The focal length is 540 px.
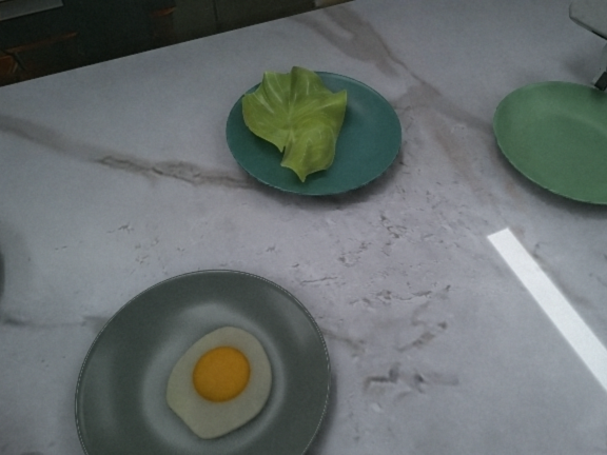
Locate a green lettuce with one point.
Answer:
(286, 104)

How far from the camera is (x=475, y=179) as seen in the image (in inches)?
21.08

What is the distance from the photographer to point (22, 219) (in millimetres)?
503

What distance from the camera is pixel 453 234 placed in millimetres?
495

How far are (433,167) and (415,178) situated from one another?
2.5 cm

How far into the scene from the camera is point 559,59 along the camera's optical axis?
654mm

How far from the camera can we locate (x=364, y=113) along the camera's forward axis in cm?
57.8

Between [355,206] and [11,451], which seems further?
[355,206]

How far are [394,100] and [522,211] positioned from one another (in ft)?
0.633

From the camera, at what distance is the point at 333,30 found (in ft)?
2.241

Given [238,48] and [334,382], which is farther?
[238,48]

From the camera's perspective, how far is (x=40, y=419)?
0.398 meters

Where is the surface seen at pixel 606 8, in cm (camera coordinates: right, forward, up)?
(32.0, 54.9, 23.1)

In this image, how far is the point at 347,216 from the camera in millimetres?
507

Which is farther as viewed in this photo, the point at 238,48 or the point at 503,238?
the point at 238,48

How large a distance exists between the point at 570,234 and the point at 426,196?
0.140m

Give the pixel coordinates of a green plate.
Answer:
[594,133]

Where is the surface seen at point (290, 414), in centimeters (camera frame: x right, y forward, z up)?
(-0.9, 38.9, -13.5)

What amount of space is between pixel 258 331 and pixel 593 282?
0.979ft
